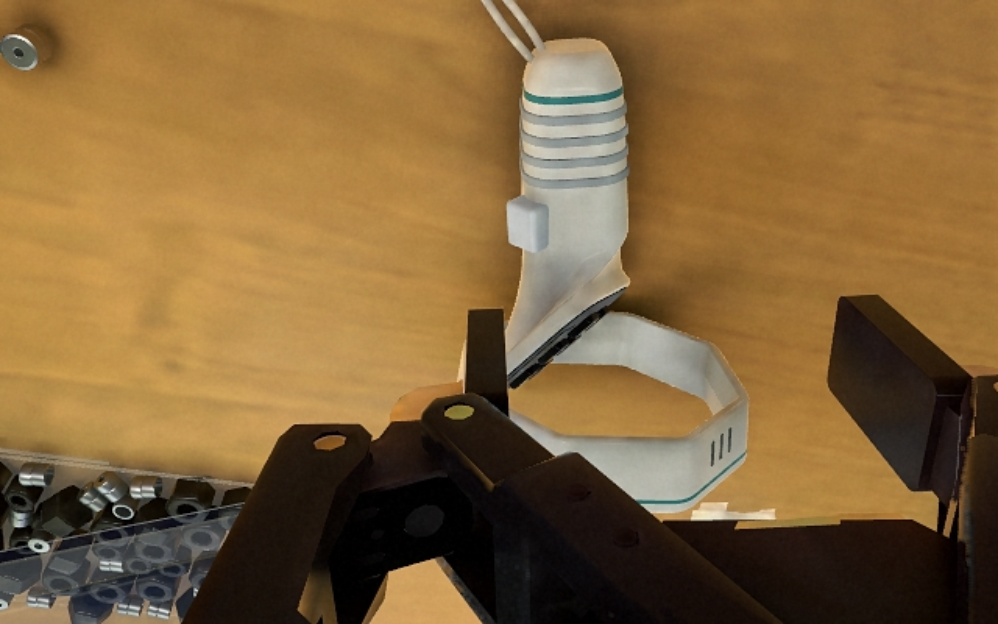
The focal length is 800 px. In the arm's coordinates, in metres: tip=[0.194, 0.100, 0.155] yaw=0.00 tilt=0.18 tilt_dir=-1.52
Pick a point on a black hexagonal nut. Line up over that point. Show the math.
Black hexagonal nut: pixel (58, 523)
Where the gripper would land: (612, 183)
Gap right in the picture ≈ -0.214 m
Gap up in the picture ≈ -0.148 m
Picture right, in the arm's axes = (cos(yaw), sin(yaw)) = (cos(0.00), sin(0.00)) = (1.000, 0.000)
Picture up, in the arm's axes = (-sin(yaw), cos(yaw)) = (0.000, 1.000)
Move = gap right · picture right + gap up · picture up = -0.214 · (1.000, 0.000) + (-0.148) · (0.000, 1.000) = (-0.214, -0.148) m
Goal = tip + move = (0.194, 0.100) + (-0.214, -0.148) = (-0.020, -0.048) m
Length of the move = √((-0.214)² + (-0.148)²) = 0.260 m
Lined up before the move (within 0.02 m)? 0.260 ≥ 0.02, so no
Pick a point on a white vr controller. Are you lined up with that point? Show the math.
White vr controller: pixel (571, 223)
Where the gripper would land: (612, 183)
Gap right in the picture ≈ -0.012 m
Gap up in the picture ≈ -0.012 m
Picture right, in the arm's axes = (cos(yaw), sin(yaw)) = (cos(0.00), sin(0.00)) = (1.000, 0.000)
Picture up, in the arm's axes = (-sin(yaw), cos(yaw)) = (0.000, 1.000)
Move = gap right · picture right + gap up · picture up = -0.012 · (1.000, 0.000) + (-0.012) · (0.000, 1.000) = (-0.012, -0.012) m
Goal = tip + move = (0.194, 0.100) + (-0.012, -0.012) = (0.182, 0.088) m
Length of the move = √((-0.012)² + (-0.012)²) = 0.017 m
Lined up (within 0.02 m)? 0.017 < 0.02, so yes
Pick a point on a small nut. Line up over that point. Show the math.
Small nut: pixel (17, 499)
Where the gripper would land: (612, 183)
Gap right in the picture ≈ -0.233 m
Gap up in the picture ≈ -0.145 m
Picture right, in the arm's axes = (cos(yaw), sin(yaw)) = (cos(0.00), sin(0.00)) = (1.000, 0.000)
Picture up, in the arm's axes = (-sin(yaw), cos(yaw)) = (0.000, 1.000)
Move = gap right · picture right + gap up · picture up = -0.233 · (1.000, 0.000) + (-0.145) · (0.000, 1.000) = (-0.233, -0.145) m
Goal = tip + move = (0.194, 0.100) + (-0.233, -0.145) = (-0.039, -0.045) m
Length of the move = √((-0.233)² + (-0.145)²) = 0.274 m
Lined up before the move (within 0.02 m)? 0.274 ≥ 0.02, so no
